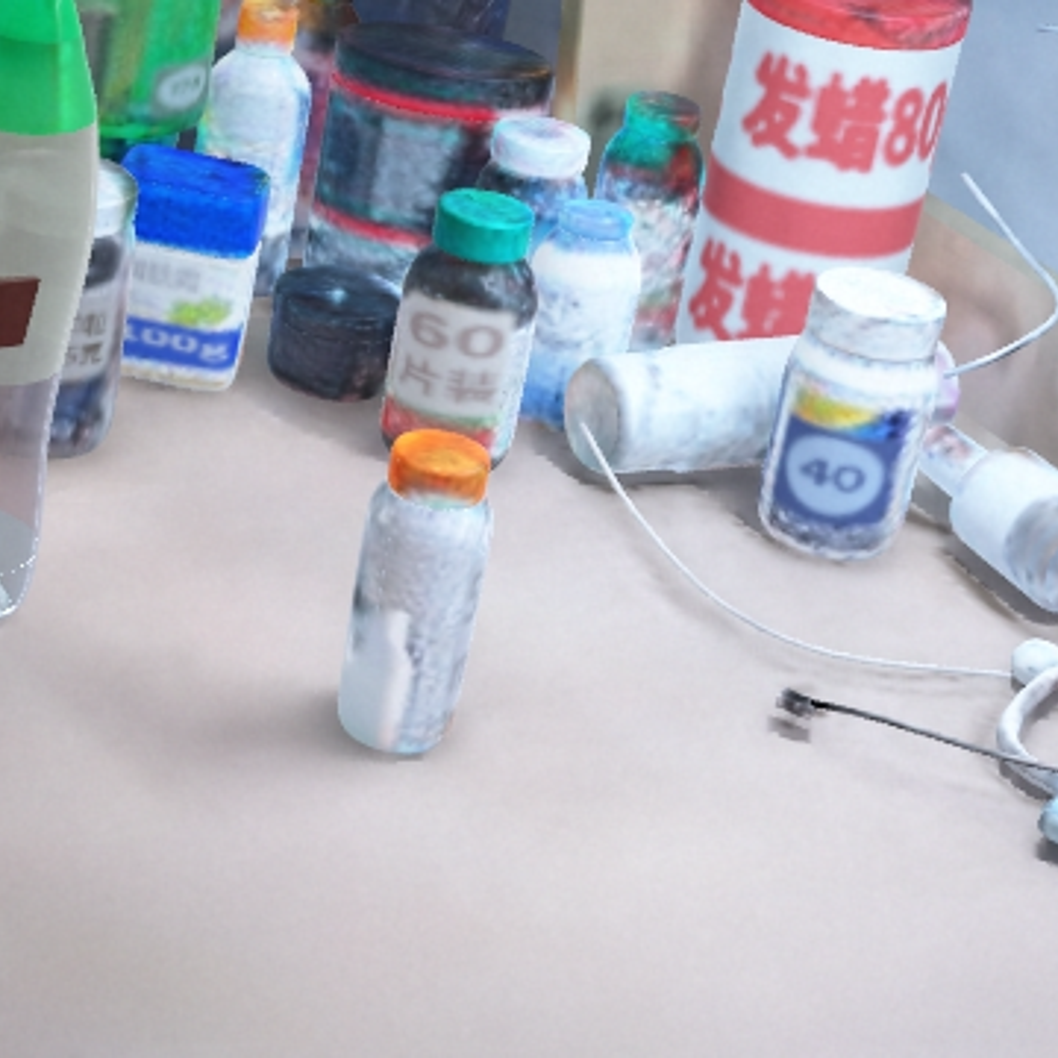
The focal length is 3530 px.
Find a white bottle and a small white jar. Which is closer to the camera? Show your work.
White bottle: pixel (407, 612), depth ≈ 118.9 cm
Small white jar: pixel (839, 489), depth ≈ 138.5 cm
Comparison: 118.9 < 138.5
Answer: white bottle
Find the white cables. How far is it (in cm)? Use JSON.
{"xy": [1030, 668], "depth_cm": 131.8}
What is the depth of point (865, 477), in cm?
138.2
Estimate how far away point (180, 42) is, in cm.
146.6
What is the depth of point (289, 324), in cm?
146.2
